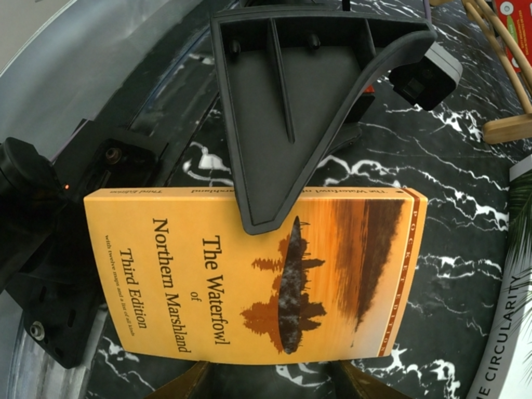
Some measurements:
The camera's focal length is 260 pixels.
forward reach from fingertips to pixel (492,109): 2 inches
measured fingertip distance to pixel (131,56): 14 inches
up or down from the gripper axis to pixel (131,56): up
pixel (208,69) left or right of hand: left
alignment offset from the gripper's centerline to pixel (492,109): right by 12 inches; up by 10 inches
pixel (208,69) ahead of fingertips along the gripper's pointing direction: 3 inches
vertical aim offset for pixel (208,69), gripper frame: up by 11 inches
